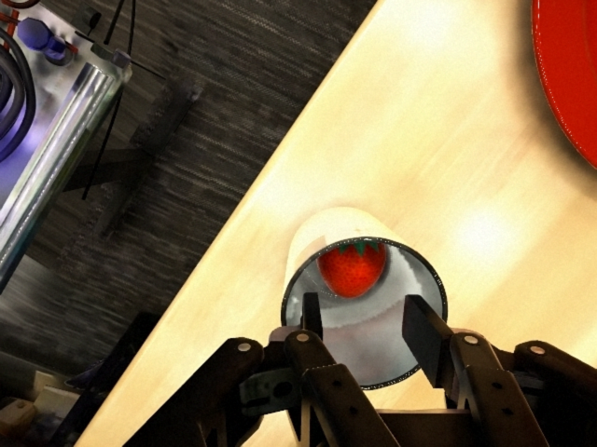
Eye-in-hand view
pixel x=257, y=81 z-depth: 45 inches
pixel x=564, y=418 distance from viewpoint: 4 inches
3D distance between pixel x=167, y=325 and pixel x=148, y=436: 8 inches
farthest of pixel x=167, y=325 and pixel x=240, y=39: pixel x=240, y=39
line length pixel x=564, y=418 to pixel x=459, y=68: 8 inches
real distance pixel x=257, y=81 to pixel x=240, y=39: 5 inches
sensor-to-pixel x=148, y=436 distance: 3 inches
